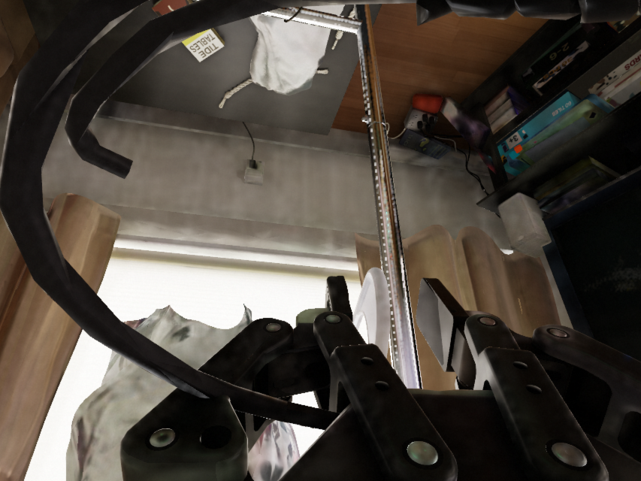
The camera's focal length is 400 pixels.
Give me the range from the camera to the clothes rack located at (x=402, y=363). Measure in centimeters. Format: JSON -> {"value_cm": 36.0}
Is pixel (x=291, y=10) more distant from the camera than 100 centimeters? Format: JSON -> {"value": false}
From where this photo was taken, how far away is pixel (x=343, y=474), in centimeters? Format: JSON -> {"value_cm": 7.1}
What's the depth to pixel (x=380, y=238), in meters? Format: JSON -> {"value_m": 0.439}
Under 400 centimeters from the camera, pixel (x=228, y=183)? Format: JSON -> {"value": true}
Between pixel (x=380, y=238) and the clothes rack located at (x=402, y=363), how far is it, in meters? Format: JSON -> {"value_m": 0.138}
